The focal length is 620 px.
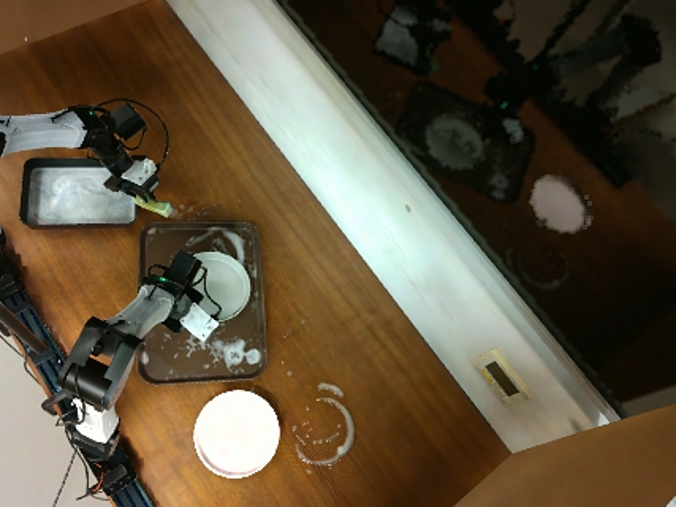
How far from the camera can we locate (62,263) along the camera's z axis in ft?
4.773

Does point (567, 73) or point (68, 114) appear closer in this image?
point (567, 73)

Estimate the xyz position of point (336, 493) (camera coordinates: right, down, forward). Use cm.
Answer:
(-0.4, 53.7, 138.7)

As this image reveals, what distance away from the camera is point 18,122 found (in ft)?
3.618

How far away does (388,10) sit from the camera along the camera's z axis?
3.670ft

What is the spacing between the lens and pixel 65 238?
148.0 cm

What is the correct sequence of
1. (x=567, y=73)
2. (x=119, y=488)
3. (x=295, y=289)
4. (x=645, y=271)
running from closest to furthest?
(x=567, y=73)
(x=645, y=271)
(x=119, y=488)
(x=295, y=289)

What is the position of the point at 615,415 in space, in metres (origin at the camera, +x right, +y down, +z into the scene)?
(0.517, 0.303, 1.176)

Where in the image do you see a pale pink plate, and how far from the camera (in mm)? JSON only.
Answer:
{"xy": [233, 439], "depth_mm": 1373}

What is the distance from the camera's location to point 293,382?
1.463 m

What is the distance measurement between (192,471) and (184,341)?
0.290 meters

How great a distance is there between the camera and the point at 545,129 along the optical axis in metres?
0.969

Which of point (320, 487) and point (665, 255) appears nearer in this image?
point (665, 255)

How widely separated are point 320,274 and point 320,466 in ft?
1.526

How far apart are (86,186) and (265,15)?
0.609 metres

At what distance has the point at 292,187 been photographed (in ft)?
5.469

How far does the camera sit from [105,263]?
1.477m
